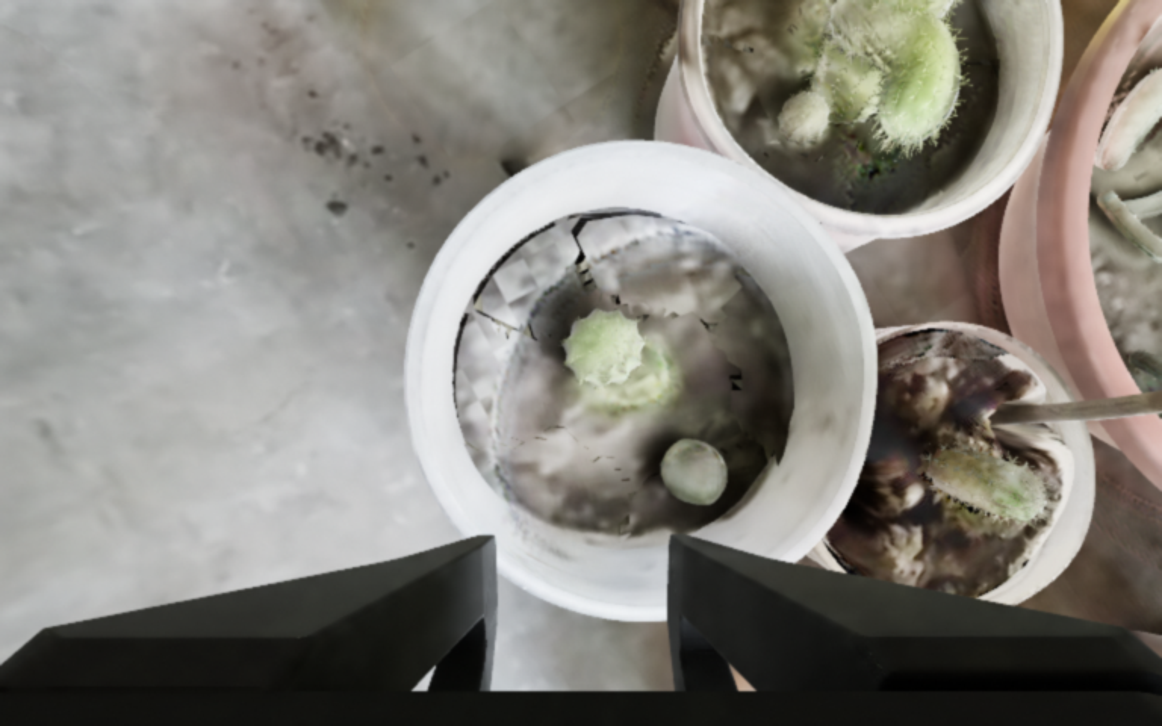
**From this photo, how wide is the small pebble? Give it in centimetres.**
about 1.8 cm

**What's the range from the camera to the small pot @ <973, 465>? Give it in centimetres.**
about 21.7 cm

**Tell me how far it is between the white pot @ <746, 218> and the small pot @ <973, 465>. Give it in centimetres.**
about 9.3 cm

